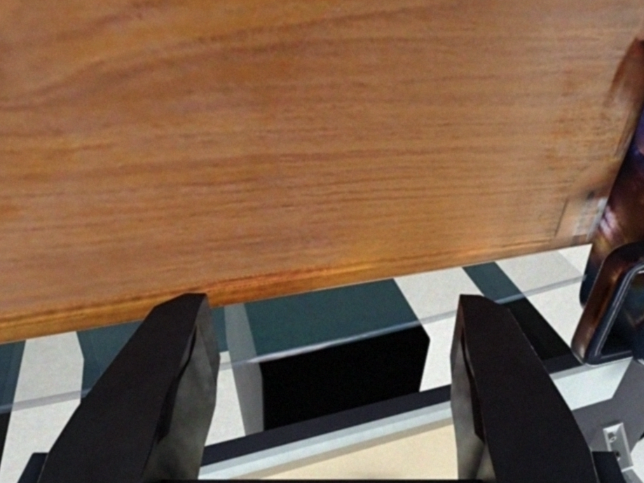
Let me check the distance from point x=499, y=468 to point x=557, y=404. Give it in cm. It's about 1.6 cm.
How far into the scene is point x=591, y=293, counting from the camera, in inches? The depth is 9.1 in.
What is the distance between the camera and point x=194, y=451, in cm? 10.8 cm.
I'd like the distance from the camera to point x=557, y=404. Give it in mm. It's about 90 mm away.
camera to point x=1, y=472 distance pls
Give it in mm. It's 1210 mm away.
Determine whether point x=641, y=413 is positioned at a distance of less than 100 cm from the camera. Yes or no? yes
